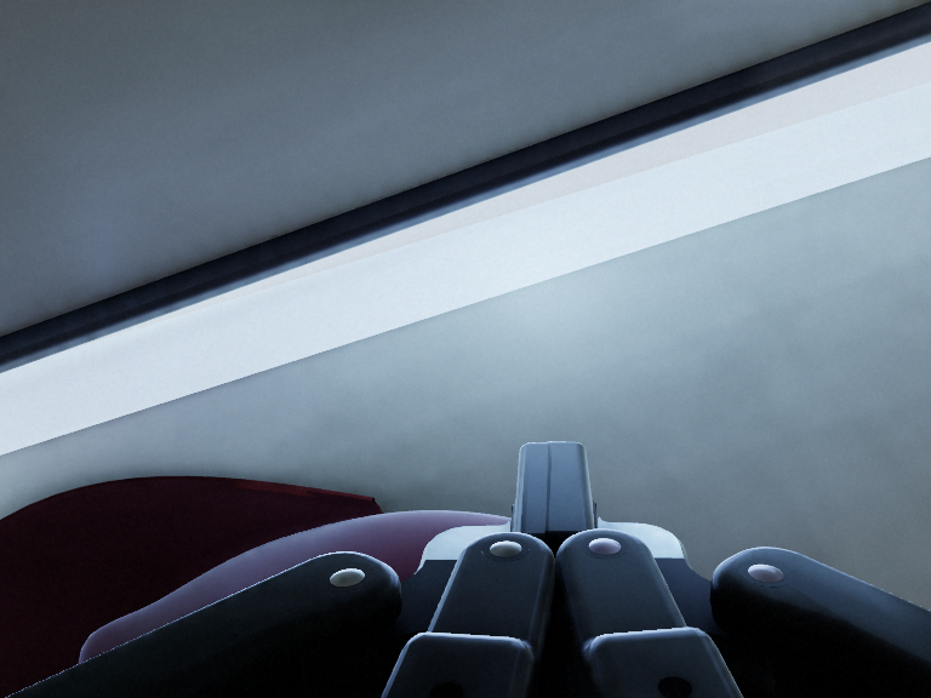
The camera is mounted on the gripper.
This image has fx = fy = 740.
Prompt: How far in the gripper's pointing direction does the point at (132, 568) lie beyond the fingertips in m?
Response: 0.052 m

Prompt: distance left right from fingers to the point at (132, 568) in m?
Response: 0.112 m to the left

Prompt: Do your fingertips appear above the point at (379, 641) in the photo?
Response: yes

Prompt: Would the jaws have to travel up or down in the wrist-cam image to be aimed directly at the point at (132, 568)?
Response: down

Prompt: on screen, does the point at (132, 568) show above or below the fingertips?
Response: below

